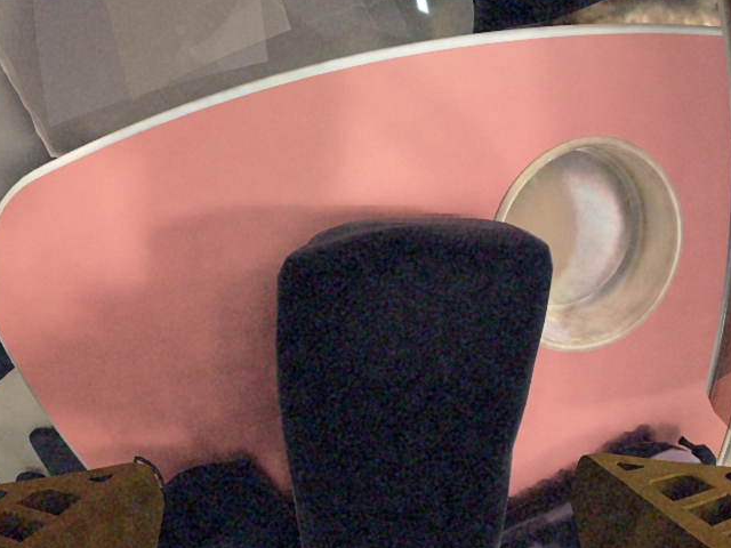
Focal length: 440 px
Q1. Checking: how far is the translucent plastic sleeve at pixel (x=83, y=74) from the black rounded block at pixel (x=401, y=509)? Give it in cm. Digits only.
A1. 36.0

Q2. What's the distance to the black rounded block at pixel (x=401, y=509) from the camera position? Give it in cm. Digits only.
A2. 10.1

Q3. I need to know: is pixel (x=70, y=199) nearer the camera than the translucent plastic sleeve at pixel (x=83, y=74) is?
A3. yes

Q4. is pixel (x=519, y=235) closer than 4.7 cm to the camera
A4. no

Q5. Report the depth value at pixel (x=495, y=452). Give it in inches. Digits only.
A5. 3.8

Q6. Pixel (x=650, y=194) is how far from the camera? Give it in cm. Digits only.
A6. 13.9

